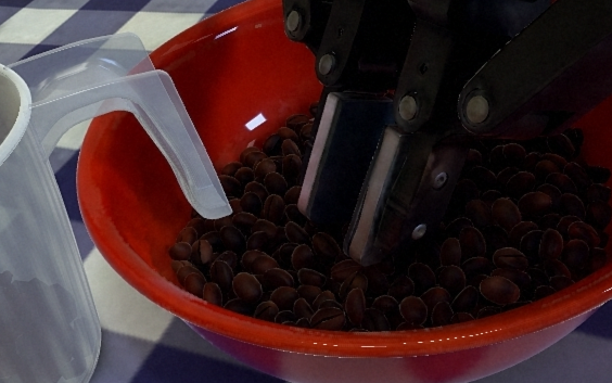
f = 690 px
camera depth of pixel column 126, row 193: 19.4 cm
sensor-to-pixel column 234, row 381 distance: 19.1 cm
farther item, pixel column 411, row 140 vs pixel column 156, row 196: pixel column 156, row 196
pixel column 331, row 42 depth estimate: 18.2 cm
